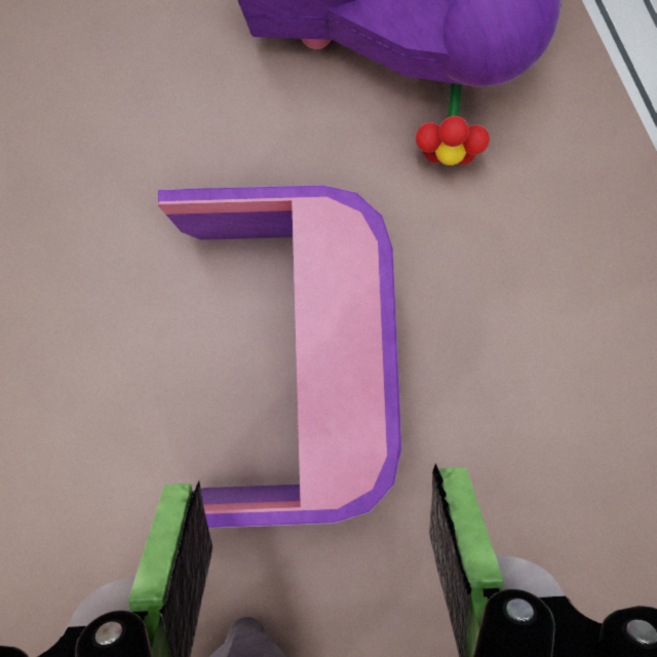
<question>Compare point [589, 610] with point [357, 348]: which one is closer to the camera? Tell me briefly.</question>
<answer>That's point [357, 348].</answer>
<question>distance point [612, 571] and the purple toy block at [358, 270]
Use metres. Tell me briefly.</question>
<answer>Estimated: 0.154 meters.</answer>
<question>Does the purple toy block at [358, 270] sit beyond the 0.5 meters mark from the camera? Answer yes or no.</question>
<answer>No</answer>
<question>Please compute the straight-line distance between point [607, 592] and point [589, 610]. Use metres. Tell me briefly.</question>
<answer>Looks like 0.009 meters.</answer>
<question>Is point [213, 49] more distant from the camera than 0.1 meters? Answer yes or no.</question>
<answer>Yes</answer>
<question>Find the depth of point [265, 488]. Use metres. Tell me briefly.</question>
<answer>Estimated at 0.224 meters.</answer>
<question>What depth would a depth sensor at the camera report for point [607, 592], in metres? Tell me briefly.</question>
<answer>I'd say 0.229 meters.</answer>
<question>Depth to point [121, 127], please. Use metres. Tell me briefly.</question>
<answer>0.246 meters from the camera.</answer>
